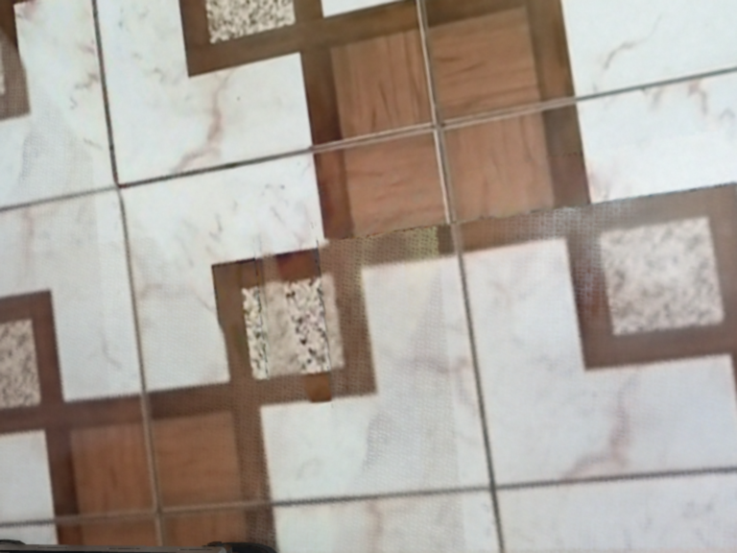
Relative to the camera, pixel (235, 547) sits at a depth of 1094 mm.
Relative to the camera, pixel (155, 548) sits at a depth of 855 mm.
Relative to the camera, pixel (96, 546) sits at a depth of 878 mm.
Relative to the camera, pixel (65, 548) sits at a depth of 878 mm.
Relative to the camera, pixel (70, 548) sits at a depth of 877 mm.
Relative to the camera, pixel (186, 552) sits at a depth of 834 mm.
